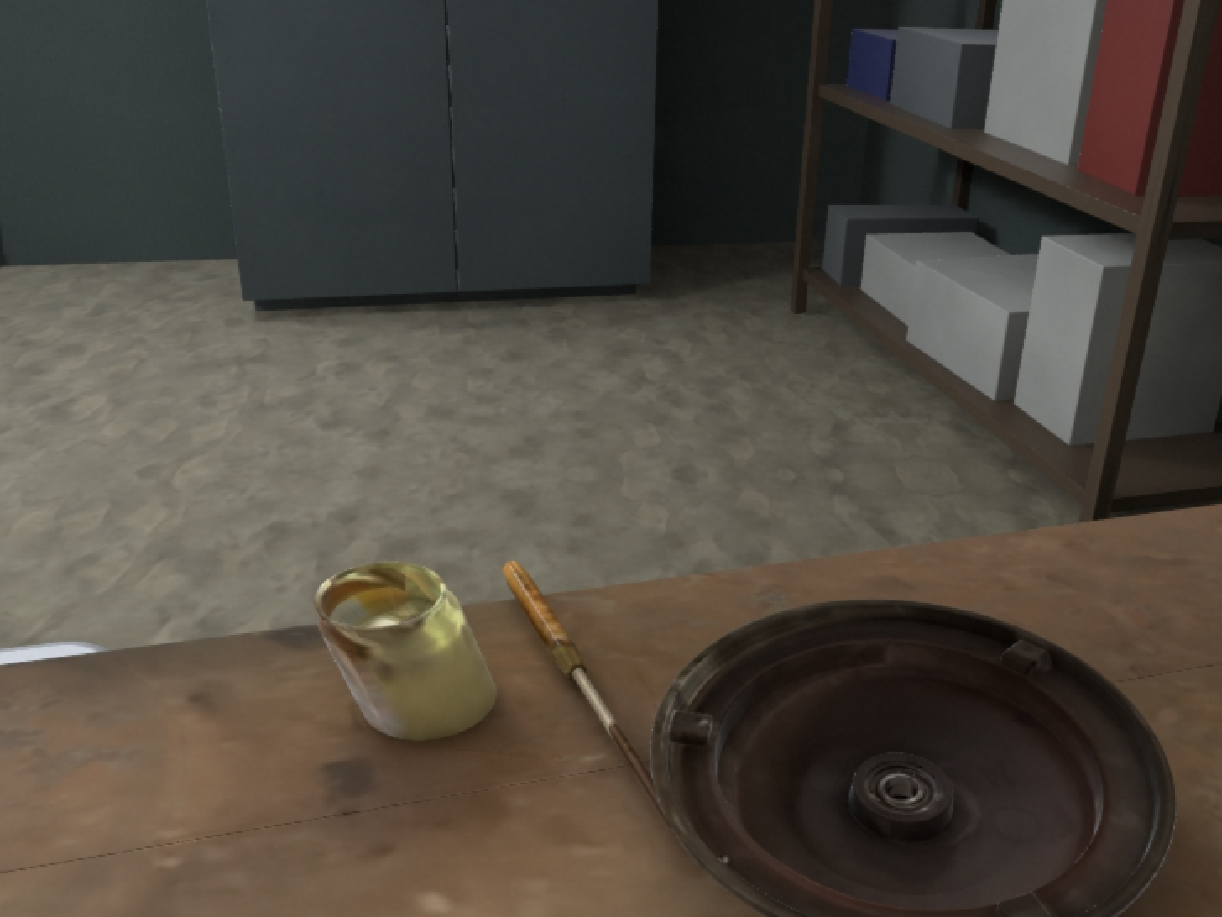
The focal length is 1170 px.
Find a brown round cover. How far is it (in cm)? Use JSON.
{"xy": [850, 723], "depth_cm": 57.2}
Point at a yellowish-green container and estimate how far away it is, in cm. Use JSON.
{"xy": [445, 686], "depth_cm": 56.1}
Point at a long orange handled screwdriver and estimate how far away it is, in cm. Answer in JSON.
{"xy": [556, 649], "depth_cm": 62.0}
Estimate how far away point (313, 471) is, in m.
1.909
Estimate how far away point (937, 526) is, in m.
1.871
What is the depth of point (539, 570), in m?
1.676
